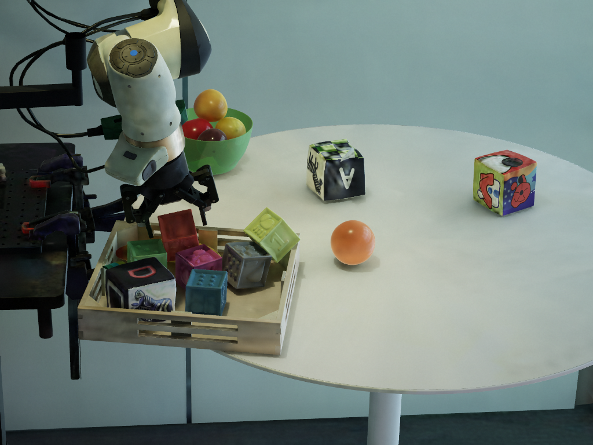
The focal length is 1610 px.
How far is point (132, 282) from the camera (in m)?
2.353
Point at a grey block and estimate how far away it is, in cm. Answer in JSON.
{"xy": [238, 262], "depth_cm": 247.6}
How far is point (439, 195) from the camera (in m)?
2.824
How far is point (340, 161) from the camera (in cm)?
275.7
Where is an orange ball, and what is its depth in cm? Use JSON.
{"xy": [349, 243], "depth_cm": 255.0}
